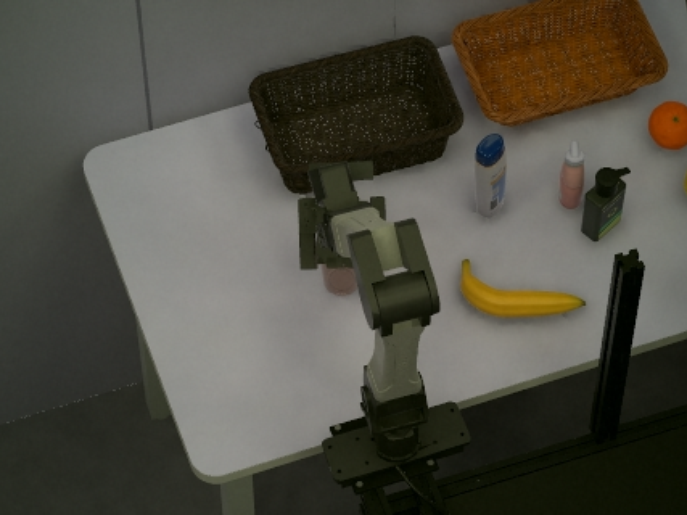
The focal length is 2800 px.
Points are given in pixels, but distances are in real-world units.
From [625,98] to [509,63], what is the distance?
0.186m

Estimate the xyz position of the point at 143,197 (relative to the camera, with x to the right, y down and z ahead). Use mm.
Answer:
(-298, -90, 4193)

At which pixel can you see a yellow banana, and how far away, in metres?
[514,301], 4.047 metres

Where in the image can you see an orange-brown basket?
(551,36)

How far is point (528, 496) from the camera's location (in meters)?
3.904

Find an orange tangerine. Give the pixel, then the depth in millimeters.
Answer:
(681, 129), 4192 millimeters

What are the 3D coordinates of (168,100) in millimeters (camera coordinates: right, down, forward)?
(-264, -236, 4221)

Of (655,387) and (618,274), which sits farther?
(655,387)

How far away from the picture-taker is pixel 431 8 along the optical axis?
4261 mm

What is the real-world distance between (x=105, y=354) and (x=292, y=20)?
0.852 m

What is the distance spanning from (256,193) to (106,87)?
274 mm

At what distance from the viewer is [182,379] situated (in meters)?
4.023

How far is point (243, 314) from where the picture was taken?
13.391 feet

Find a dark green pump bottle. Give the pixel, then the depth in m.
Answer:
(592, 216), 4.096 m

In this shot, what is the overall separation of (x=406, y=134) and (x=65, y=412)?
940mm

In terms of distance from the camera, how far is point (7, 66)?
13.186 feet

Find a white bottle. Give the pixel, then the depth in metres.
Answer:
[488,193], 4.106 metres

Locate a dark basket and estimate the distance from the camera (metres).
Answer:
(438, 131), 4.134 metres

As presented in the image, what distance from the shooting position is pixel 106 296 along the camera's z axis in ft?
15.120

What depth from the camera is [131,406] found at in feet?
15.890

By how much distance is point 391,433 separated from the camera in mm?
3828

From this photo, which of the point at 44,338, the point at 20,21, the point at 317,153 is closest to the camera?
the point at 20,21
